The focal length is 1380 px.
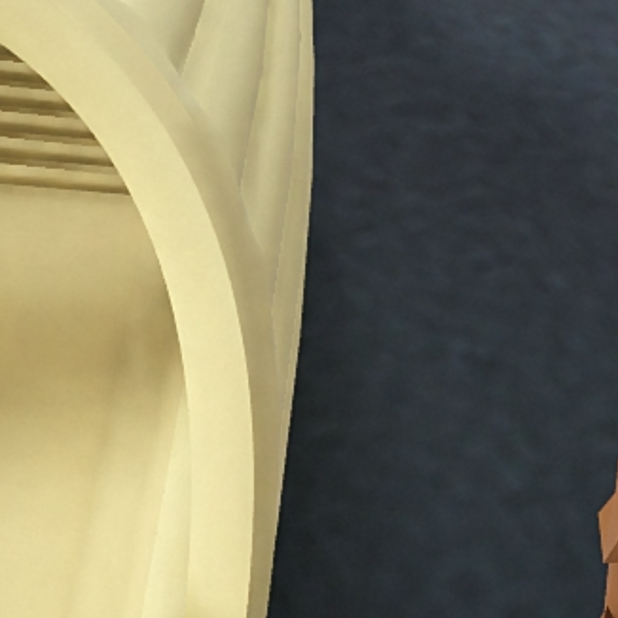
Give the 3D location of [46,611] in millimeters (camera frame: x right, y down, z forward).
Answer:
(-20, 23, 105)

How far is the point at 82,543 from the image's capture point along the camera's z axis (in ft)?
0.361

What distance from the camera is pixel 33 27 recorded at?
6.7 centimetres

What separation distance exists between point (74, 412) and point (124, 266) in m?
0.018

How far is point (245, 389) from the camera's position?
0.243 feet

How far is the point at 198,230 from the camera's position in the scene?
0.233 ft

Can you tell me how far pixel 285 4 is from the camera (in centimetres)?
10.3

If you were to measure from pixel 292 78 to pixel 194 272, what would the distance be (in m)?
0.029

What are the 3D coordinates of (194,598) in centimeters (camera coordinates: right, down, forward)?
(-0.7, 1.7, 7.9)

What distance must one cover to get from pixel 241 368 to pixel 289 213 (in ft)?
0.067

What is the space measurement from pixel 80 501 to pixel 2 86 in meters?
0.050

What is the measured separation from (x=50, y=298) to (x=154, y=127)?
0.062 meters

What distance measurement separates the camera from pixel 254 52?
0.087 metres

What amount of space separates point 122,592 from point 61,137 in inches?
2.17

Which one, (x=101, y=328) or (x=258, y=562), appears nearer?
(x=258, y=562)

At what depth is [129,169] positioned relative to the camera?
0.230 feet

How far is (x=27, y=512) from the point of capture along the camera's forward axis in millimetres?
112

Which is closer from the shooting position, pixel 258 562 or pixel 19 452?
pixel 258 562

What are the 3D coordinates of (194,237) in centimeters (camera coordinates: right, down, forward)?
(-0.6, -0.4, 7.1)

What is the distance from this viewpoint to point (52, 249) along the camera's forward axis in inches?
5.20
